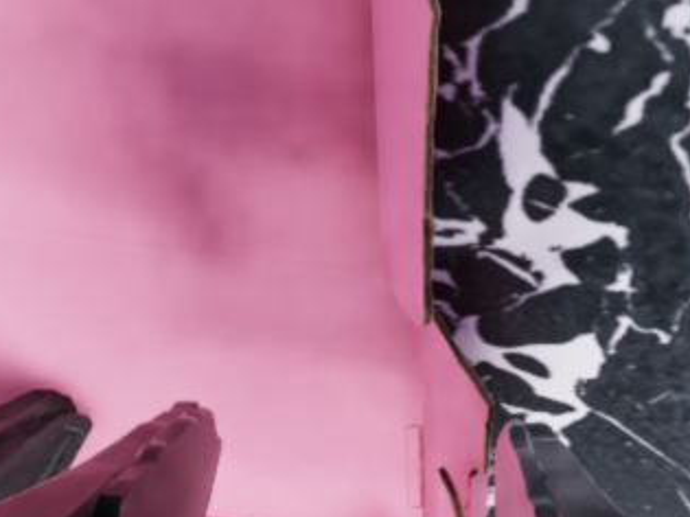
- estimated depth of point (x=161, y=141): 0.15 meters
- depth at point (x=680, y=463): 0.19 meters
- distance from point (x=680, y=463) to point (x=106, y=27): 0.14 meters
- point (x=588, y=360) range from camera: 0.17 meters
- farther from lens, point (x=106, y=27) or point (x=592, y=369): point (x=592, y=369)
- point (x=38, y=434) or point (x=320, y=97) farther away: point (x=38, y=434)
